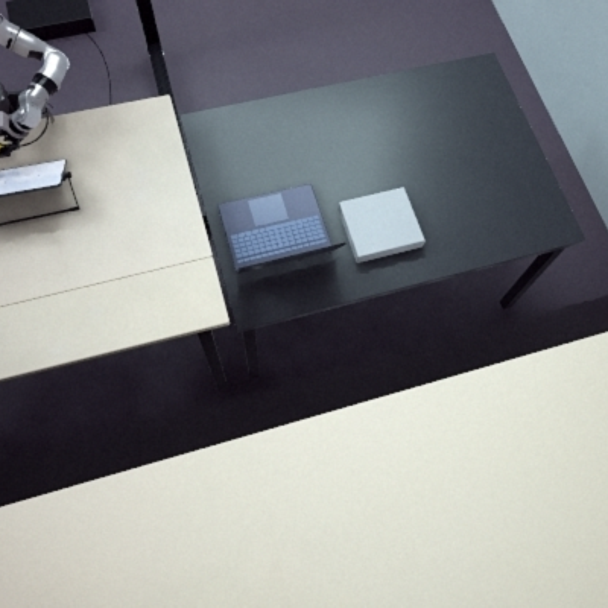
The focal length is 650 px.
Not the length, the width: how wide is the white box located at x=391, y=228?
Options: 0.35 metres | 0.22 metres
=> 0.22 metres
How far from the camera would you say the white box located at x=391, y=228 is?
Options: 2.02 metres | 1.35 metres
=> 2.02 metres
